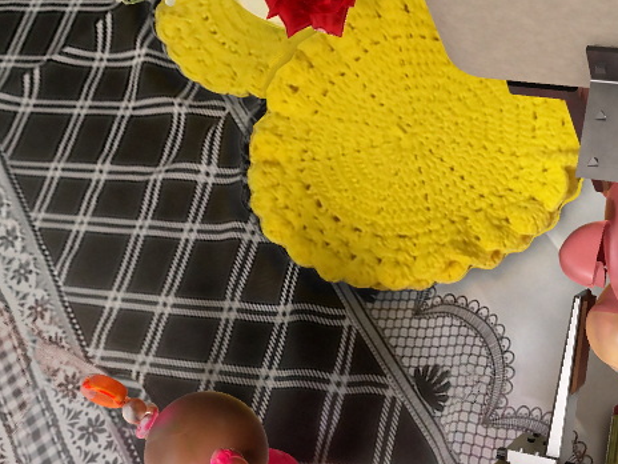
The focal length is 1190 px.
Q: Between the battery seen at (617, 440) and pixel (79, 48), what's the distance?
(A) 13 in
(B) 25 in
(C) 7 in
A: (B)
Q: Which object lies further away from the lens, the battery seen at (617, 440) or pixel (79, 48)?
(A) pixel (79, 48)
(B) the battery seen at (617, 440)
A: (A)
Q: Distance of pixel (429, 106) from camera < 20 in?
(A) Yes
(B) No
A: (B)
Q: What's the spatial distance between pixel (137, 192) and pixel (429, 106)?
(A) 10 in
(B) 5 in
A: (A)
Q: Please report the distance between the lens and pixel (325, 15).
(A) 63 in
(B) 36 in
(C) 20 in
A: (B)
Q: How far into the scene is pixel (295, 58), counting from the camera?
(A) 117 in
(B) 68 in
(C) 23 in
(D) 40 in
A: (D)
Q: If I drew a straight line from pixel (325, 15) to pixel (476, 27), how long would it be?
(A) 20 in
(B) 11 in
A: (A)
Q: Let me know the depth of pixel (137, 192).
(A) 40 in
(B) 26 in
A: (A)
